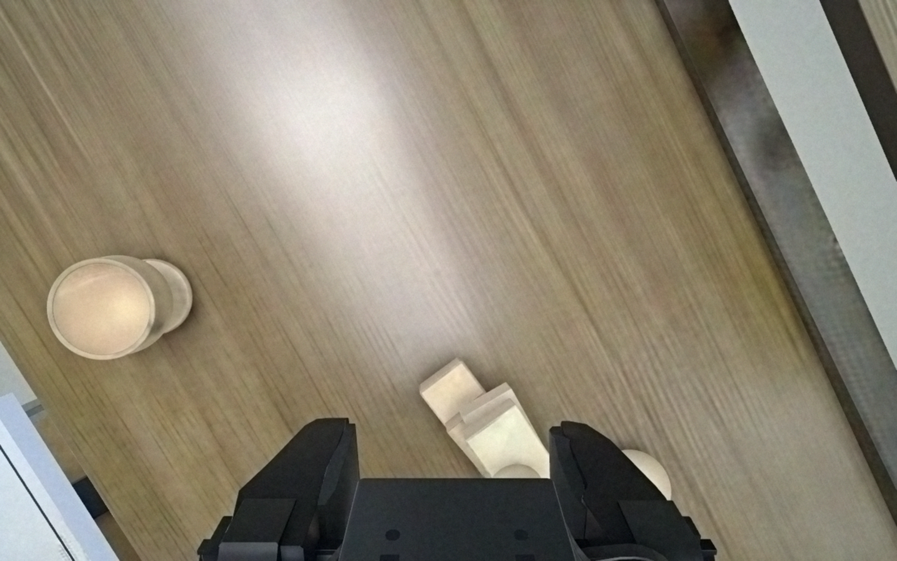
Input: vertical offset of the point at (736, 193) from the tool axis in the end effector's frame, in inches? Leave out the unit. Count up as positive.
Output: 1.6
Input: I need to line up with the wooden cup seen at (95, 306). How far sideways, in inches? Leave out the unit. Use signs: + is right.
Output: -6.9
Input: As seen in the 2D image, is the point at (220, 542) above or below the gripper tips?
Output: Below.
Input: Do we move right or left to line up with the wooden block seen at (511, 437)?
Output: right
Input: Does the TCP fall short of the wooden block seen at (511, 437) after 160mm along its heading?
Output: No.
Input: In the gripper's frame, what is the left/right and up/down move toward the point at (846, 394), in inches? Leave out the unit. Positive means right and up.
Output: 10.0, -3.3
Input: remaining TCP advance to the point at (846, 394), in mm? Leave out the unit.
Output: 192
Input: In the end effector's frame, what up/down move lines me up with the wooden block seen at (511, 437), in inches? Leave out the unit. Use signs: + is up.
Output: -2.6
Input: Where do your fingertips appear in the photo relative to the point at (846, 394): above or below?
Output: Below.
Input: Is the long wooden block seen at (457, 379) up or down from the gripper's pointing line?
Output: down
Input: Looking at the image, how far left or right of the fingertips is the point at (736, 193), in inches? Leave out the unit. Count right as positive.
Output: 6.8
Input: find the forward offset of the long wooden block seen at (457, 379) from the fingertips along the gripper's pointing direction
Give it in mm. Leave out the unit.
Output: 156
